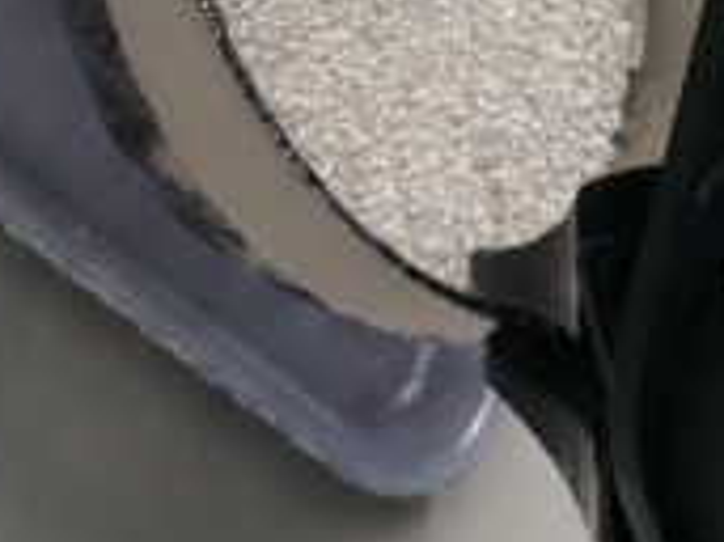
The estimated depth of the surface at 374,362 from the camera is 40.6 centimetres.
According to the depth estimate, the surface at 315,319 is 39.7 centimetres from the camera.
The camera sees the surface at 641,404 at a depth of 26.5 centimetres.
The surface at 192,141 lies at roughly 31.0 centimetres from the camera.
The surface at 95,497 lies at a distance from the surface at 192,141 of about 7.9 centimetres.
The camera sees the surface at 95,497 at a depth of 36.1 centimetres.
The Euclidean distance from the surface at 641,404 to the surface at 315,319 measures 13.9 centimetres.
